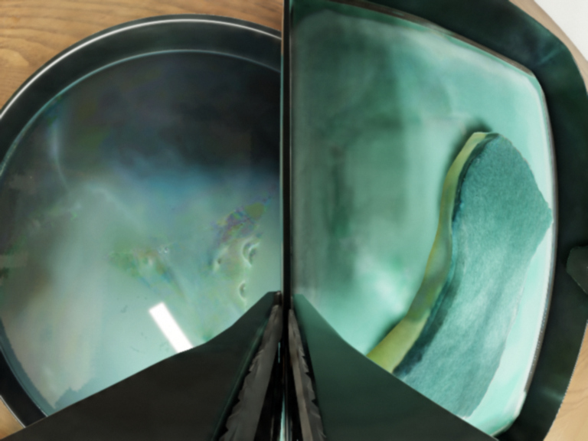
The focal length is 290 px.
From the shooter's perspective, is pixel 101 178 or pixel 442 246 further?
pixel 101 178

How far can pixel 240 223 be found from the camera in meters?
0.166

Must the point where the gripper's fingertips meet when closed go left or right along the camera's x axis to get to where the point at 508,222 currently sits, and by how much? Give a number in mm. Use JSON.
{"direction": "right", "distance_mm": 89}

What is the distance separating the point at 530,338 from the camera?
0.431 ft

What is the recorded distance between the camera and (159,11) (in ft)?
0.509

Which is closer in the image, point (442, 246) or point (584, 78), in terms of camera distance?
point (442, 246)

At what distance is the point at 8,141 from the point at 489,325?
0.985 ft

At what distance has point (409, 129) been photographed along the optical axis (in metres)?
0.104

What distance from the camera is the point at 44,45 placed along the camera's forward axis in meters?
0.137

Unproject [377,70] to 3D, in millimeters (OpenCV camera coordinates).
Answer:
(34, -60, 103)

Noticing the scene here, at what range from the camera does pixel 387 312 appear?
4.16 inches

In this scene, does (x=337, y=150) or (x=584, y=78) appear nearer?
(x=337, y=150)

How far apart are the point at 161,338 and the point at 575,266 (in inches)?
10.12

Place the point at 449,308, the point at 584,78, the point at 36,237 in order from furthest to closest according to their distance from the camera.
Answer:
the point at 584,78
the point at 36,237
the point at 449,308

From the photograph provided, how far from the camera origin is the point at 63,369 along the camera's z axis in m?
0.143

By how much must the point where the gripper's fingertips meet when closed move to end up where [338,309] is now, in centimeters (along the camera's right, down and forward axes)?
(1.8, 0.6, 1.9)

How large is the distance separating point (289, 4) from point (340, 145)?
2.00 inches

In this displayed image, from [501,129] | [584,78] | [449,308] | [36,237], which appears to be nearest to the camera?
[449,308]

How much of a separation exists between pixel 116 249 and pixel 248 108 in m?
0.117

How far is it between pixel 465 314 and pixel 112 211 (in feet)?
0.617

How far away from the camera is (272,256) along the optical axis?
0.170 m

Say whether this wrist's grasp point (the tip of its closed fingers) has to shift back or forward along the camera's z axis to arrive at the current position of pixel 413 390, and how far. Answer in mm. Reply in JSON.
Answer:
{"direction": "back", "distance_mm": 54}

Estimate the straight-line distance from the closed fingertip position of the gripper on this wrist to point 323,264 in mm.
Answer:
24

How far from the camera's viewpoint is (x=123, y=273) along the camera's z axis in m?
0.154

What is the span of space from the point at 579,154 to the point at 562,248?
5.9 centimetres

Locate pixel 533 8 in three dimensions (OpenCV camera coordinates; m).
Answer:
(0.345, -0.305, 0.234)

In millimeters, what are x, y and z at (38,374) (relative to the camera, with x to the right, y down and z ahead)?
(-195, 118, 138)
